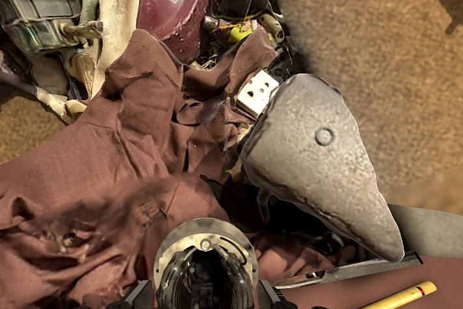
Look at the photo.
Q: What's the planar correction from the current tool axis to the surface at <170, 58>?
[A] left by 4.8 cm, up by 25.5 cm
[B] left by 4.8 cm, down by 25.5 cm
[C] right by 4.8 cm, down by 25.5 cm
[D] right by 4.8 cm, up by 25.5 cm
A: A
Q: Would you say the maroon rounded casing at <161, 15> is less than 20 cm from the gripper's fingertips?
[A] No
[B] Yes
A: A
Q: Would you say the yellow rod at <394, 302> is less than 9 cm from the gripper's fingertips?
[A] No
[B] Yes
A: A
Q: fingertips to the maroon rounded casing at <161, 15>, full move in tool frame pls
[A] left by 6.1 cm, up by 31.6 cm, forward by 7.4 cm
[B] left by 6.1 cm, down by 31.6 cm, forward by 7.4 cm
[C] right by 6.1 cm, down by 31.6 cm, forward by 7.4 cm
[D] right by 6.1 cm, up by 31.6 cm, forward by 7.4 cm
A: A
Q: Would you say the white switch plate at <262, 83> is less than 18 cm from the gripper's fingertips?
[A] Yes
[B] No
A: B
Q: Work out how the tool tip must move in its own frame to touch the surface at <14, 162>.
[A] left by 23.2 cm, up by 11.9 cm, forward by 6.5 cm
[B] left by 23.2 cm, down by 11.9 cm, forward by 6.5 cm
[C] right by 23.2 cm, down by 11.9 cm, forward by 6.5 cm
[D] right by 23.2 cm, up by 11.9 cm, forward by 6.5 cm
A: A
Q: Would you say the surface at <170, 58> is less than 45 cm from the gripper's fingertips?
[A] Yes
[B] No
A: A
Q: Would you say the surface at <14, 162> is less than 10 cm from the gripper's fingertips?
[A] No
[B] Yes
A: A
